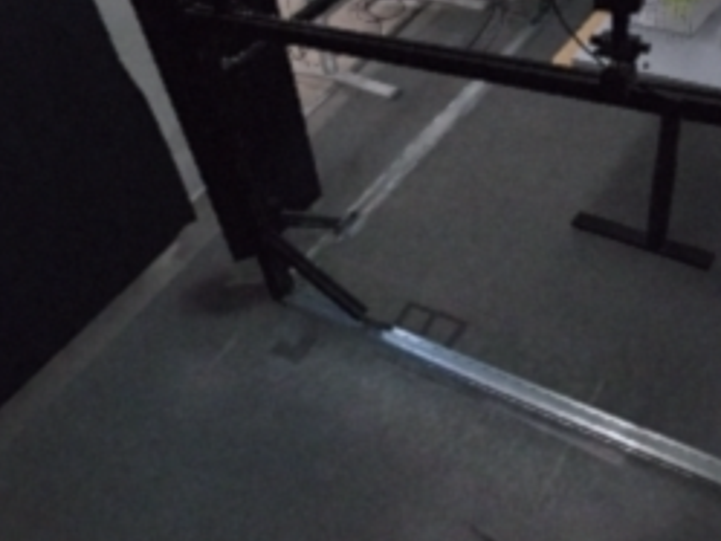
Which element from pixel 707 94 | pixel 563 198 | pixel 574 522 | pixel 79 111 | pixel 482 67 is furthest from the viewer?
pixel 563 198

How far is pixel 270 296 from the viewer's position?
2.50 m

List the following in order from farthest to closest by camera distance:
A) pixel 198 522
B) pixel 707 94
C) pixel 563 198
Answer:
pixel 563 198, pixel 198 522, pixel 707 94

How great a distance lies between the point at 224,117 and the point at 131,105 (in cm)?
52.3

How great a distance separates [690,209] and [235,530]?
1.64 metres

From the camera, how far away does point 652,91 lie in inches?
47.65

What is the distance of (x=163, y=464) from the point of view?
2134 millimetres

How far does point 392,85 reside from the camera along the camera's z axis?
10.565 ft

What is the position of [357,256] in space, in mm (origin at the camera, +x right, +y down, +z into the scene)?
(-13, -49, 2562)

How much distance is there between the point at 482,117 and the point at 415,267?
0.80 metres

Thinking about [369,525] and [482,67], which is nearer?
[482,67]

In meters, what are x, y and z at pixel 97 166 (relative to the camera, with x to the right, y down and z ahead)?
(-0.797, -0.314, 2.295)

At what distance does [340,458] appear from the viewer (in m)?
2.06

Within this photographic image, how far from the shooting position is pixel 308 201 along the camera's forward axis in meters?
2.51

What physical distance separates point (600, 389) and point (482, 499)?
0.44 metres

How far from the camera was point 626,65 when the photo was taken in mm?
1234

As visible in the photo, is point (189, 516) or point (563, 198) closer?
point (189, 516)

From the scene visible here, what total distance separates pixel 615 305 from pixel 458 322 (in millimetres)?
437

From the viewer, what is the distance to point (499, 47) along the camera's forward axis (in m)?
3.27

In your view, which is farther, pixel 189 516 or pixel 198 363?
pixel 198 363

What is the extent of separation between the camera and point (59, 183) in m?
2.21

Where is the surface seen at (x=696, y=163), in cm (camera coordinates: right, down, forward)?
(108.8, -35.2, 259.5)

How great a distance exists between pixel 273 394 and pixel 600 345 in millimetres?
910
